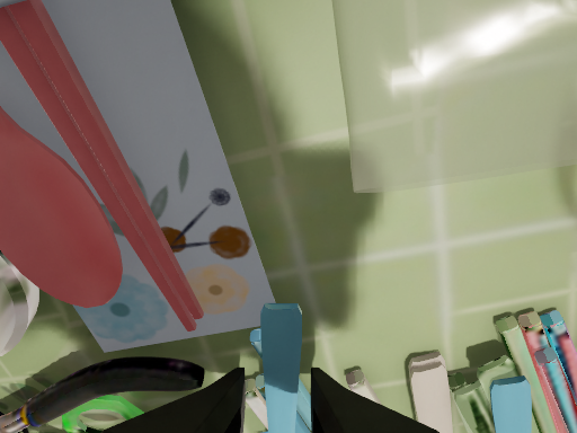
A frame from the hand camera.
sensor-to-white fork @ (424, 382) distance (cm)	17.3
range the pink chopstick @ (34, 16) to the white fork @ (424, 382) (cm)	15.6
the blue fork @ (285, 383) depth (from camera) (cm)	16.9
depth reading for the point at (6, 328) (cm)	14.3
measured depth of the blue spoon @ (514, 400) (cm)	16.9
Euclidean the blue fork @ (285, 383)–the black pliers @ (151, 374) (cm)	4.4
